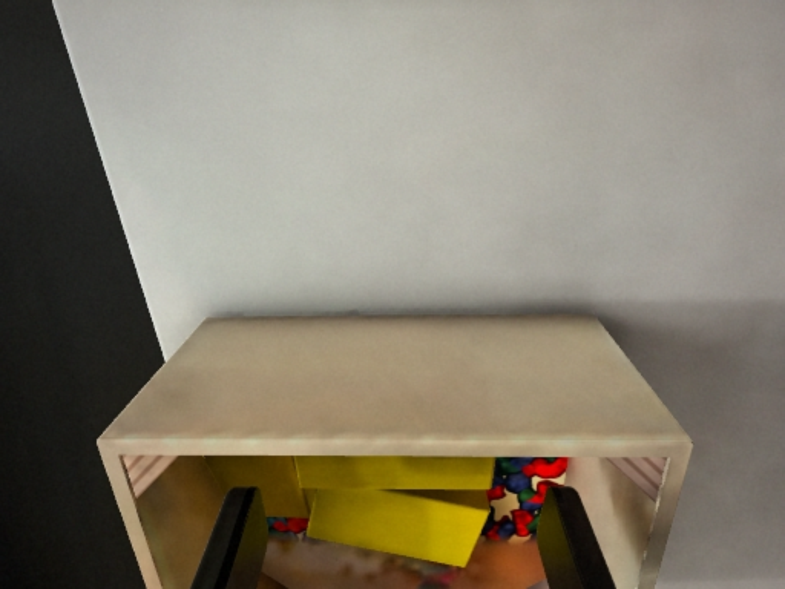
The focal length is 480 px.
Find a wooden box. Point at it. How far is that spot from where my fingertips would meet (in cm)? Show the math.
Where the fingertips would meet: at (401, 483), depth ~ 12.7 cm
Wooden box: at (557, 358), depth ~ 13.4 cm
Forward = object depth - fingertip depth = 13.4 - 12.7 = 0.7 cm
Right of the fingertips ~ 4.4 cm
Down from the fingertips ~ -3.3 cm
Total distance = sqrt(forward**2 + right**2 + down**2) = sqrt(0.7**2 + 4.4**2 + (-3.3)**2) = 5.5 cm
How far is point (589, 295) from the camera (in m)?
0.156
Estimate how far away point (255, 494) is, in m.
0.112
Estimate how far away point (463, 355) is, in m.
0.136
